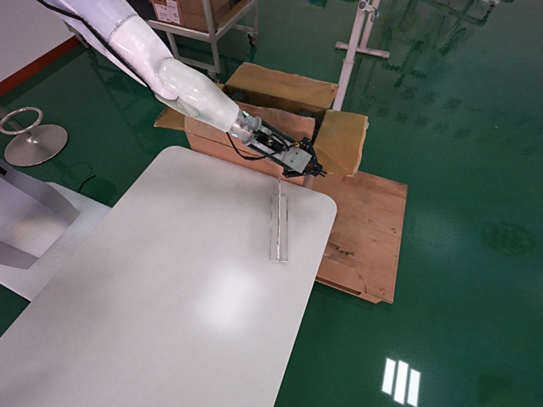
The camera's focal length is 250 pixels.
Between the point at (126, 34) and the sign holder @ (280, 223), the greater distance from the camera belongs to the sign holder @ (280, 223).
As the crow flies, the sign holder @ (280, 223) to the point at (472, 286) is 114.7 centimetres.
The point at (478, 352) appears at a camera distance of 109.2 centimetres.
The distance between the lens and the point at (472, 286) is 123.8 centimetres.
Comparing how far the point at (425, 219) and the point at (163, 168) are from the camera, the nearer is the point at (163, 168).
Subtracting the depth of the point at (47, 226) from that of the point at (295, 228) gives -28.4 centimetres.
